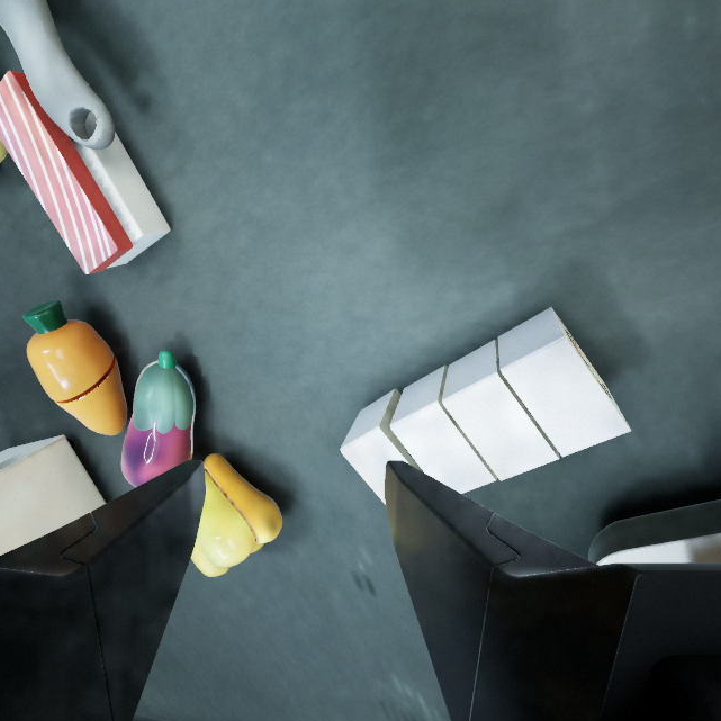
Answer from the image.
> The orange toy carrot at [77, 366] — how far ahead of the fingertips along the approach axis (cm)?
11.7 cm.
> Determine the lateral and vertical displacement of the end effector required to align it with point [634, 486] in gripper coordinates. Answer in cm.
Right by 13.9 cm, down by 3.7 cm.
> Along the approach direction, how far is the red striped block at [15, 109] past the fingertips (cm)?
9.9 cm.
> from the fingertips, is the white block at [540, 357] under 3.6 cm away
No.
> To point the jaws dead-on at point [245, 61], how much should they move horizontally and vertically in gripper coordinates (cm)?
Left by 2.0 cm, up by 12.8 cm.
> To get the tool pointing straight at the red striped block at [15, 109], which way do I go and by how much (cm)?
Left by 11.5 cm, up by 11.2 cm.
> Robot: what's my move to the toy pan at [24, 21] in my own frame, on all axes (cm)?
Left by 10.1 cm, up by 13.8 cm, forward by 9.0 cm.
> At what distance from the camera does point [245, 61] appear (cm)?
17.0 cm.
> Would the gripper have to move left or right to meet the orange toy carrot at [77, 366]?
Left.
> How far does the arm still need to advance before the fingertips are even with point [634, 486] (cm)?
5.8 cm.
